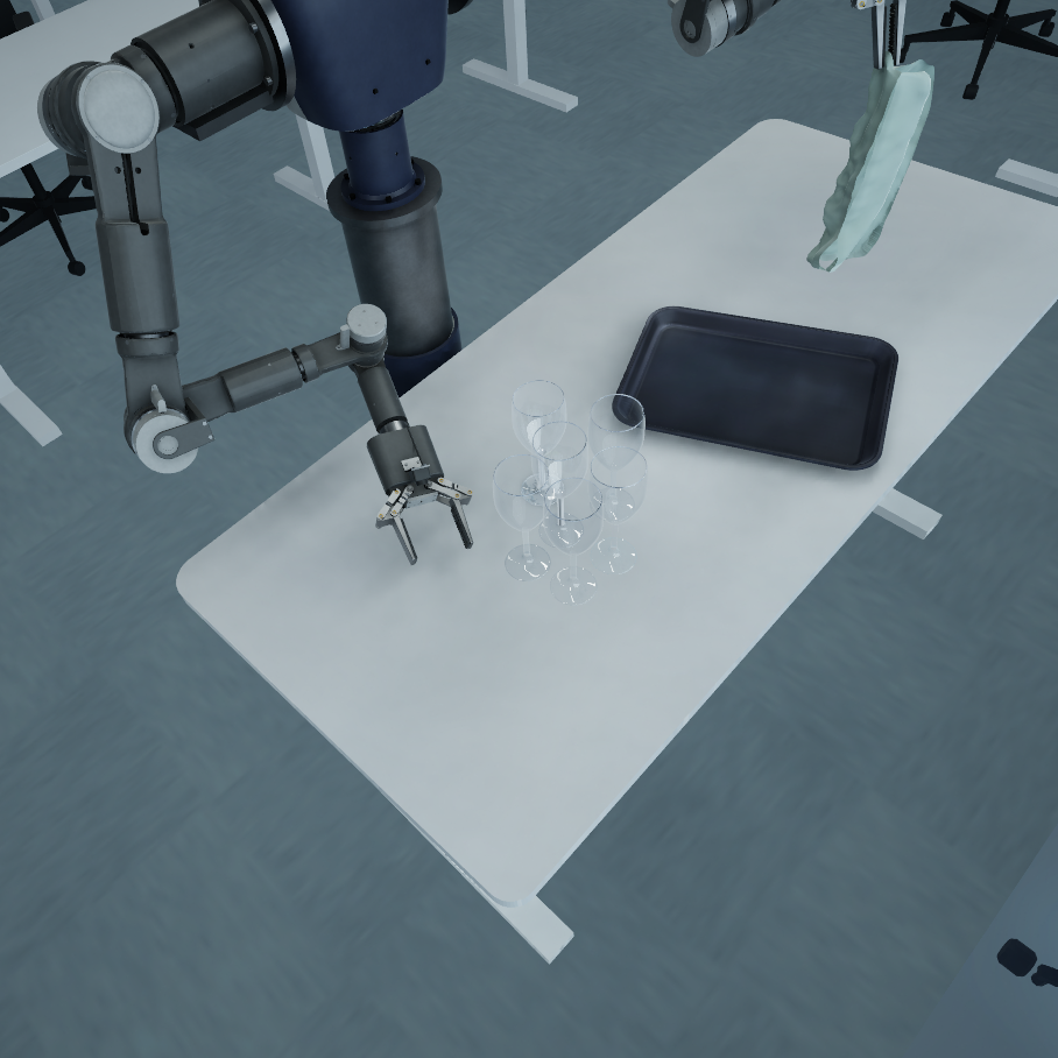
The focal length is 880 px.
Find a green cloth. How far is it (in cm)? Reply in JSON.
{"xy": [872, 160], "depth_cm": 108.9}
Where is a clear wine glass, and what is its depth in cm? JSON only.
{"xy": [582, 515], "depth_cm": 116.3}
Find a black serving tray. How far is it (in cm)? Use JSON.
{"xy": [838, 422], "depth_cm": 137.0}
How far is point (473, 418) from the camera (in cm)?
146.3
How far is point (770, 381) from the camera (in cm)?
143.7
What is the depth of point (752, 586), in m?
1.214
